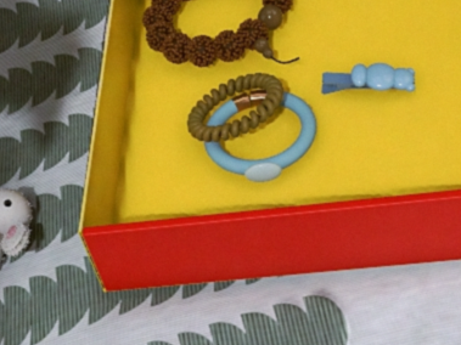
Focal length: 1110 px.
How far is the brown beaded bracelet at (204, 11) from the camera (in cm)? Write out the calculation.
Actual size: about 9.7 cm
Edge pixels: (143, 14), (290, 8)
Size in the image = sqrt((290 - 143)^2 + (14 - 8)^2) = 147 px
Distance = focal length * actual size / size in the image = 1110 * 9.7 / 147 = 73.2 cm
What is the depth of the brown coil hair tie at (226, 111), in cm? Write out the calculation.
Actual size: about 6.2 cm
Edge pixels: (189, 132), (280, 82)
Size in the image = sqrt((280 - 189)^2 + (132 - 82)^2) = 104 px
Distance = focal length * actual size / size in the image = 1110 * 6.2 / 104 = 66.2 cm
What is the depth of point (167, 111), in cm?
69.8
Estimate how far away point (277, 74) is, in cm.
69.9
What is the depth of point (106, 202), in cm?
63.4
